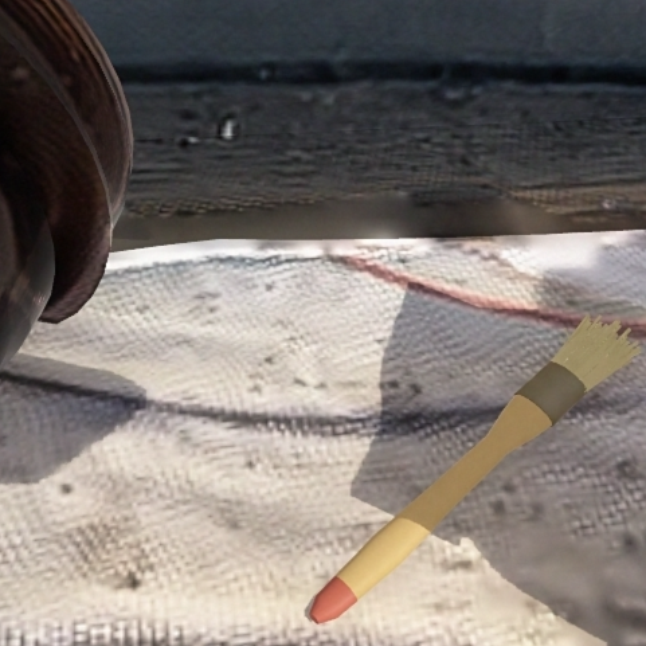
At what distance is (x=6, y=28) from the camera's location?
202 mm

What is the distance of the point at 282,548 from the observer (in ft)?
0.741

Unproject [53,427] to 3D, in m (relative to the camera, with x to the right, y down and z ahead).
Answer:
(-0.070, 0.027, 0.240)

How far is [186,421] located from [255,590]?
0.050 m

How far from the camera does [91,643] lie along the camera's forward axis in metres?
0.211

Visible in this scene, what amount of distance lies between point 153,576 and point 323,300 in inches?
3.88

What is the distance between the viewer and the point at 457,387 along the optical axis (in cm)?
26.3

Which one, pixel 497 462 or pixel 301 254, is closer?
pixel 497 462

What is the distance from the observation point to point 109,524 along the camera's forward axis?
0.749 ft

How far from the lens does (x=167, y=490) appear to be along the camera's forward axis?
235 millimetres

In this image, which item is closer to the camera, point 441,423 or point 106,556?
point 106,556

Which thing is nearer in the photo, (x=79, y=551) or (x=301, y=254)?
(x=79, y=551)

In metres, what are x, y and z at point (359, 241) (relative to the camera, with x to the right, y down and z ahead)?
(0.012, -0.026, 0.296)

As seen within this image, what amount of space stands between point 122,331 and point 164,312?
0.013 meters

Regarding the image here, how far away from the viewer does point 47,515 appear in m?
0.230

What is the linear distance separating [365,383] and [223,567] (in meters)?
0.067

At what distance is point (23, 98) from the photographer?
0.204 m

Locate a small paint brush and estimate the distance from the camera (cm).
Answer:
(537,396), 25.5 cm
